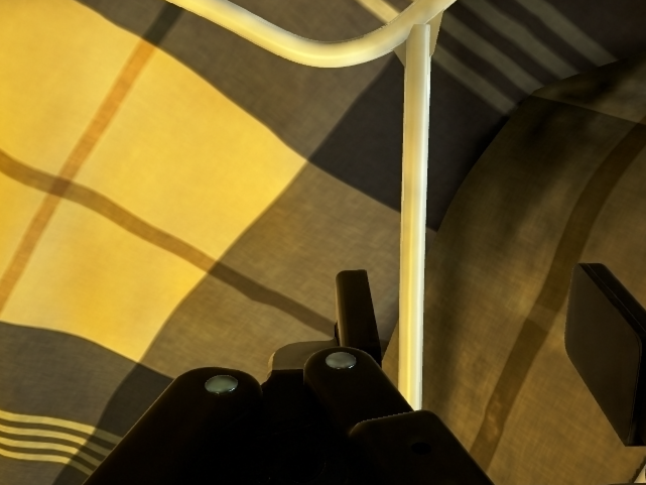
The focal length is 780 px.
What's the camera's distance to point (x=274, y=171)?
About 0.32 m.
Depth of point (x=592, y=363) from the viewer?
About 0.16 m.
Judging by depth only, is point (x=527, y=375) nearer to the viewer than point (x=141, y=159)? Answer yes or no.
Yes.
how far past point (x=576, y=170) is point (x=86, y=457), depth-wise
About 0.18 m.
Is point (x=484, y=308) at less than 0.19 m from the camera? Answer yes or no.
No.
